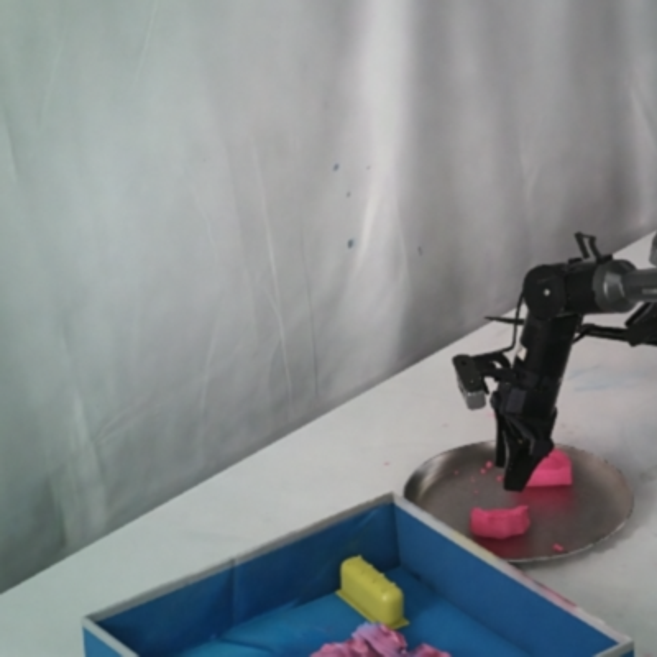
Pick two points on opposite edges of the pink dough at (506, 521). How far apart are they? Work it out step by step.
Actual size ≈ 6.6 cm
Endpoints: (469, 523), (528, 521)
Apparent size = √((528 - 469)² + (523 - 521)²) = 59 px
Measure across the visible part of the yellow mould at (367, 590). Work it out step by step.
Actual size ≈ 9.5 cm
Endpoints: (341, 569), (408, 623)
Apparent size = √((408 - 341)² + (623 - 569)²) = 86 px
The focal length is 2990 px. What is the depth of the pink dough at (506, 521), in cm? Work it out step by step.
Depth = focal length × actual size / apparent size = 2990 × 6.6 / 59 = 334.5 cm
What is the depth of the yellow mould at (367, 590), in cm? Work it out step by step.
Depth = focal length × actual size / apparent size = 2990 × 9.5 / 86 = 330.3 cm
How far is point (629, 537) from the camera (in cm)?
332.4
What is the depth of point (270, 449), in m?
3.490
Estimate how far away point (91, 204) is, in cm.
328.7
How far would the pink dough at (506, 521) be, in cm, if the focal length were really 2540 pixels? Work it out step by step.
Depth = focal length × actual size / apparent size = 2540 × 6.6 / 59 = 284.1 cm
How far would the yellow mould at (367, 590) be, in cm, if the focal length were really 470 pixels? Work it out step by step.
Depth = focal length × actual size / apparent size = 470 × 9.5 / 86 = 51.9 cm
